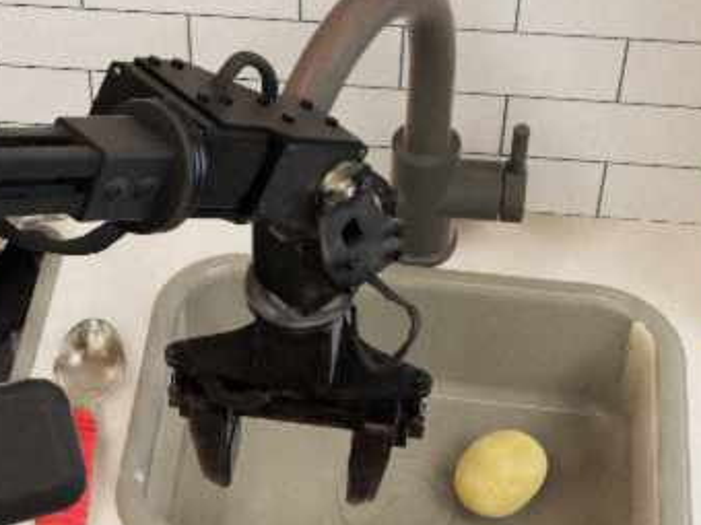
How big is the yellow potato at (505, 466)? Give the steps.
Real size ≈ 4.5 cm
Opposite edges: (467, 506), (533, 439)
Size in pixels = √((533 − 467)² + (506 − 439)²) = 94 px
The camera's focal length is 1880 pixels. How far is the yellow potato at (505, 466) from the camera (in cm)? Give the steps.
Depth = focal length × real size / size in pixels = 1880 × 4.5 / 94 = 90.0 cm
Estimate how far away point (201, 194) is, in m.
0.58
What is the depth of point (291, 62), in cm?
88.1
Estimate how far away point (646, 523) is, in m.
0.82
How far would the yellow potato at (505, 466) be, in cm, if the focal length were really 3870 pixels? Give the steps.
Depth = focal length × real size / size in pixels = 3870 × 4.5 / 94 = 185.3 cm
